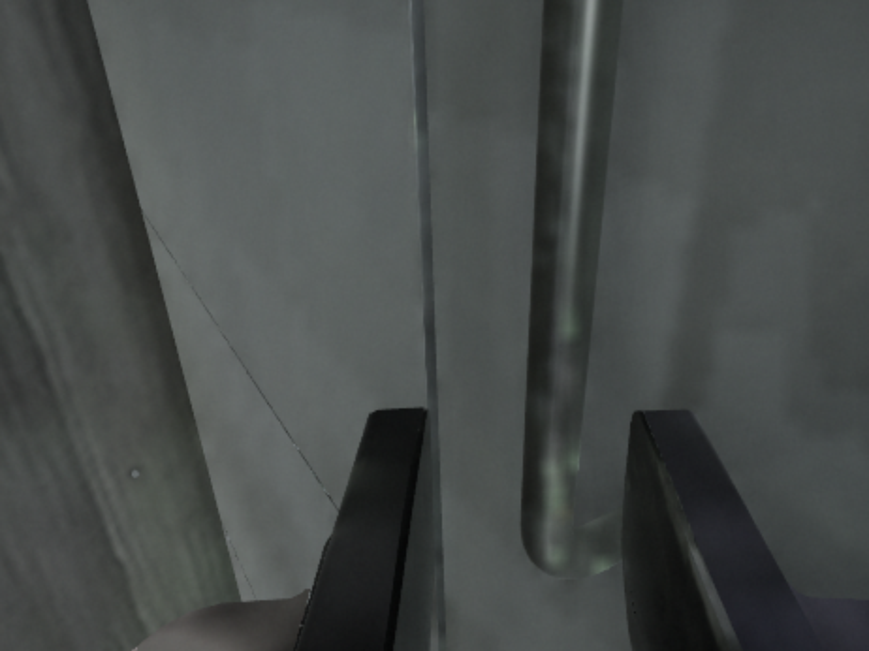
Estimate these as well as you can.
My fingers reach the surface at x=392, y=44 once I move 2.5 cm to the left, 4.9 cm up and 9.8 cm forward.
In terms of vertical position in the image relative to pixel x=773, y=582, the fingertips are further up.
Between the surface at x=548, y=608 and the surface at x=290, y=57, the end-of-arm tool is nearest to the surface at x=548, y=608.
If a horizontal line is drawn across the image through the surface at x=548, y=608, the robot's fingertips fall above it.
